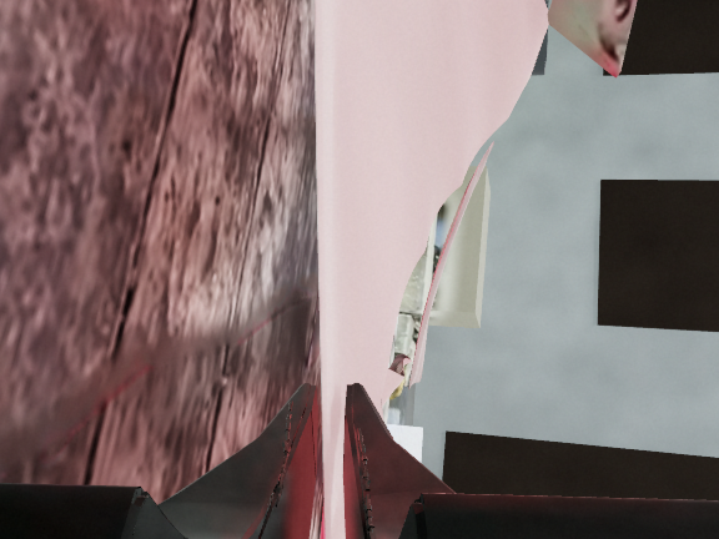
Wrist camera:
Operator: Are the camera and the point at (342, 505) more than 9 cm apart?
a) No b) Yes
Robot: b
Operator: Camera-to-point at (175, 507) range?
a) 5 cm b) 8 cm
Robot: b
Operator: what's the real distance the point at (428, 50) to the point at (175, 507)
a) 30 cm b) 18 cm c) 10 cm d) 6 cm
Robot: b
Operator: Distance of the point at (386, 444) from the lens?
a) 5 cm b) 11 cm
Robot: b
